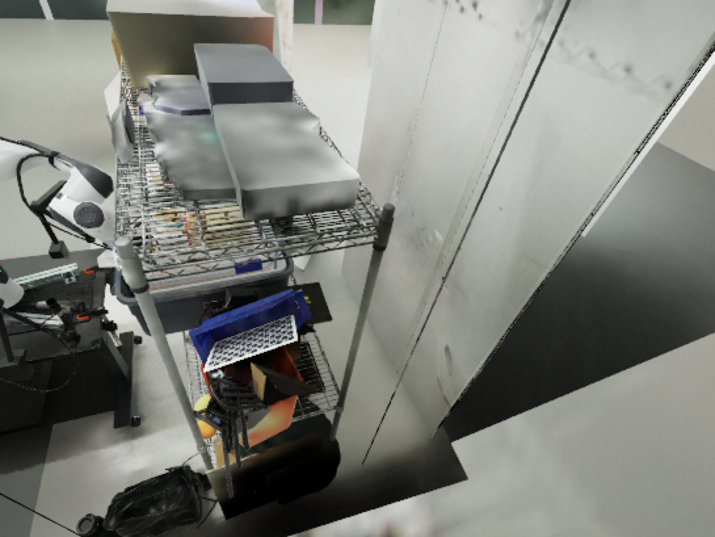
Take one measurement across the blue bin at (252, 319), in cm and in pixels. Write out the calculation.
Real size: about 37.2 cm
Opposite edges: (195, 346), (306, 304)
Size in pixels = sqrt((306 - 195)^2 + (346 - 304)^2) = 119 px
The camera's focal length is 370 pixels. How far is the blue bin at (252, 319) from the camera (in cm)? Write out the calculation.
Depth = focal length * real size / size in pixels = 370 * 37.2 / 119 = 115.7 cm
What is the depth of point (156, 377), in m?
2.14
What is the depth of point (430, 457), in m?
1.98
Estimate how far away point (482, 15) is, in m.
1.18
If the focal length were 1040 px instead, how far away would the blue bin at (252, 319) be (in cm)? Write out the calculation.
Depth = focal length * real size / size in pixels = 1040 * 37.2 / 119 = 325.1 cm
